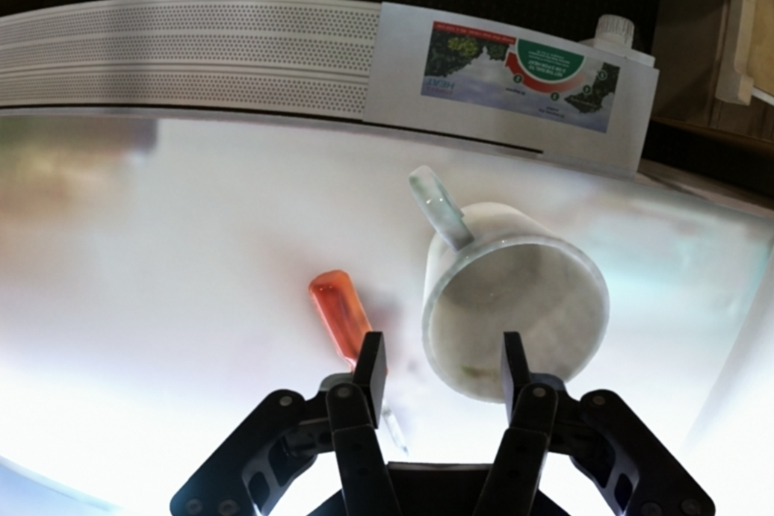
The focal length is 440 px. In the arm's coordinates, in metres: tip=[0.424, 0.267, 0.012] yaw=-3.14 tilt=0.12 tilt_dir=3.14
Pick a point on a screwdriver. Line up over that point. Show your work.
Screwdriver: pixel (341, 295)
Going straight down, the gripper lands at: (432, 283)
Error right in the picture ≈ -0.057 m
Error up in the picture ≈ -0.022 m
Picture right, in the arm's axes = (cos(yaw), sin(yaw)) = (cos(-3.14), sin(-3.14)) = (-1.000, -0.002)
Picture up, in the arm's axes = (-sin(yaw), cos(yaw)) = (0.002, -1.000)
Move = error right × picture right + error up × picture up = -0.057 × (-1.000, -0.002) + (-0.022) × (0.002, -1.000) = (0.057, 0.022) m
New position = tip + move = (0.424, 0.267) + (0.057, 0.022) = (0.481, 0.289) m
Length of the move = √(0.057² + 0.022²) = 0.061 m
Already lined up (within 0.02 m)? 0.061 ≥ 0.02, so no
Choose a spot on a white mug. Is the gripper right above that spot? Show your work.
White mug: pixel (506, 260)
Going straight down, the gripper lands at: (432, 283)
Error right in the picture ≈ 0.055 m
Error up in the picture ≈ -0.011 m, ignoring height (the point only appears above the landing spot because of the viewpoint)
Picture right, in the arm's axes = (cos(yaw), sin(yaw)) = (cos(-3.14), sin(-3.14)) = (-1.000, -0.002)
Picture up, in the arm's axes = (-sin(yaw), cos(yaw)) = (0.002, -1.000)
Move = error right × picture right + error up × picture up = 0.055 × (-1.000, -0.002) + (-0.011) × (0.002, -1.000) = (-0.055, 0.011) m
New position = tip + move = (0.424, 0.267) + (-0.055, 0.011) = (0.369, 0.278) m
Length of the move = √((-0.055)² + 0.011²) = 0.056 m
Lined up (within 0.02 m)? 0.056 ≥ 0.02, so no
